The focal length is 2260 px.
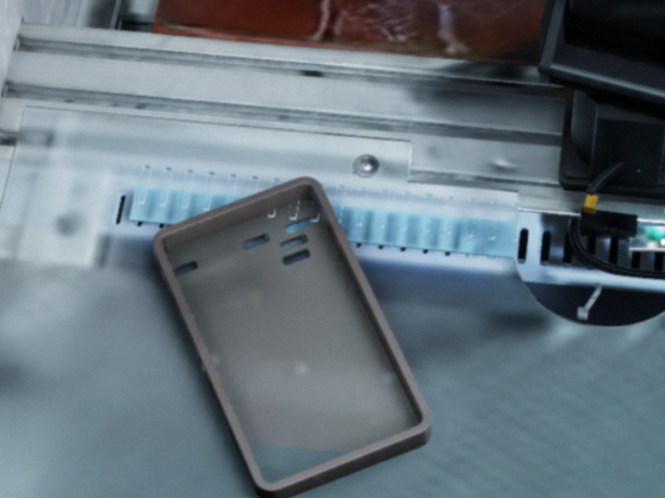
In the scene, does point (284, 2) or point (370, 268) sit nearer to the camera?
point (370, 268)

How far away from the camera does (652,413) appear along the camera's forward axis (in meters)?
1.057

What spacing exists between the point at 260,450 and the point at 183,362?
0.061m

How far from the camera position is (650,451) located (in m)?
1.047

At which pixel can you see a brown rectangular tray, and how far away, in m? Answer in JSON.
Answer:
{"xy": [311, 349], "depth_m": 1.079}

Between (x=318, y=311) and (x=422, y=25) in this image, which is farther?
(x=422, y=25)

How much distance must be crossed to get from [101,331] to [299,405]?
0.105 m

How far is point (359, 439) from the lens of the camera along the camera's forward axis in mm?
1055

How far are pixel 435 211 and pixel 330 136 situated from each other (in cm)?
7.0

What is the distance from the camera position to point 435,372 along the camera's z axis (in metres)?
1.073

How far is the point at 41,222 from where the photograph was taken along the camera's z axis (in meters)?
1.125

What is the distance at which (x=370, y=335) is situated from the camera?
3.547ft

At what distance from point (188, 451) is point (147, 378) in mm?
44

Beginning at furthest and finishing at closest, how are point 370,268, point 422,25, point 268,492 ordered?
point 422,25 → point 370,268 → point 268,492

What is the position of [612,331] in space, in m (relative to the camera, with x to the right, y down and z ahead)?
(0.134, 0.039, 1.082)

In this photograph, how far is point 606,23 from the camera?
1.052 meters

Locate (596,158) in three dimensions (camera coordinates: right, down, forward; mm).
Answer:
(129, -44, 1100)

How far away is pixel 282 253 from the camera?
1105mm
